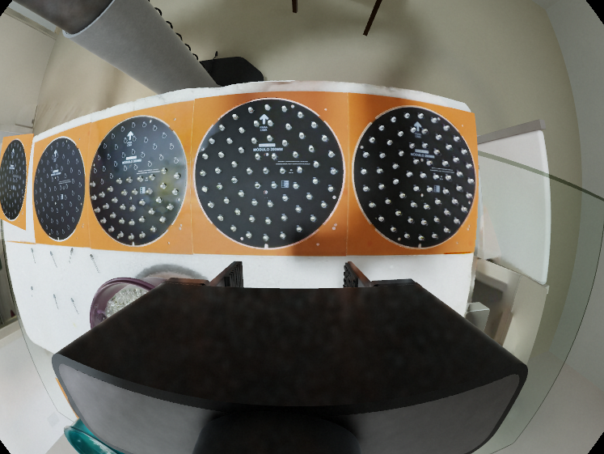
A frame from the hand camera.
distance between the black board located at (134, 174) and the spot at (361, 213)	12.4 in.
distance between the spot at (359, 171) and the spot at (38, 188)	23.1 in.
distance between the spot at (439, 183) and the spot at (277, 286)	10.0 in.
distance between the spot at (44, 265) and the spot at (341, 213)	22.7 in.
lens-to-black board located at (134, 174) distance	11.7 in.
